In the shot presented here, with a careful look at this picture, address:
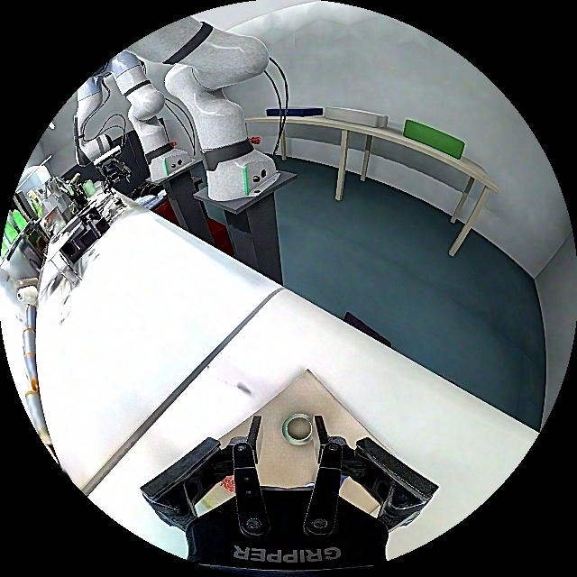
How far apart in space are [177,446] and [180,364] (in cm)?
11.0

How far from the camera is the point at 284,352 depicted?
233mm

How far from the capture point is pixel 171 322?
26.0 cm

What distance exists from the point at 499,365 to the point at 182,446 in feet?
6.116

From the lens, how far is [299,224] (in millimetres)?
1693

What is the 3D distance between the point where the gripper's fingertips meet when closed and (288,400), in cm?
4.7

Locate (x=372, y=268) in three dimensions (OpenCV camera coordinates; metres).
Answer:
(0.618, -0.149, 1.372)

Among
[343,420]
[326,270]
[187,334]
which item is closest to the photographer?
[343,420]

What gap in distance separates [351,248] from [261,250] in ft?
3.470

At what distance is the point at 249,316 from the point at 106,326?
28.0cm

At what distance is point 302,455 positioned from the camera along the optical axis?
0.149 m

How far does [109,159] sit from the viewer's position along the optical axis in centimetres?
47.1

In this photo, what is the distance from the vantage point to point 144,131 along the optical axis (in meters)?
0.454

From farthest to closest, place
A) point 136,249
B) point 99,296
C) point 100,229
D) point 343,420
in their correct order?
point 100,229
point 136,249
point 99,296
point 343,420

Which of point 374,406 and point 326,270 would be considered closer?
point 374,406

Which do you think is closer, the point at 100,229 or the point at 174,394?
the point at 174,394

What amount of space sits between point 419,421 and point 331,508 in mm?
199

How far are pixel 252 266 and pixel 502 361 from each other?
1.889 m

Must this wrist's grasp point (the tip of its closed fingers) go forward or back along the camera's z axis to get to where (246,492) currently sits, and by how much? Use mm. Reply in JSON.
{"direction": "back", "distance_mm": 83}

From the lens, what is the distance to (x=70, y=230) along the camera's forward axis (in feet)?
1.104

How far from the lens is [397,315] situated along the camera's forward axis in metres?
1.138

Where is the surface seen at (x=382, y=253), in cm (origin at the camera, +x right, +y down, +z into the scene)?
(75.1, -27.7, 145.7)

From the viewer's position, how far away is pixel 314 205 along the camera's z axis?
6.164 feet

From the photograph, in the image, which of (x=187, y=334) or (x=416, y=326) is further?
(x=416, y=326)

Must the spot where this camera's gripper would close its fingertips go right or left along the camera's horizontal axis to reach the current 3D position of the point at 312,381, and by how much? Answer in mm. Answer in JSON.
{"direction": "right", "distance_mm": 26}

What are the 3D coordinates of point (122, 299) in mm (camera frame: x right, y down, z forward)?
(-316, 21, 287)

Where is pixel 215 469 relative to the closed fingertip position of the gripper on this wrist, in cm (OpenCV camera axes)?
(-4.3, -0.2, -5.8)
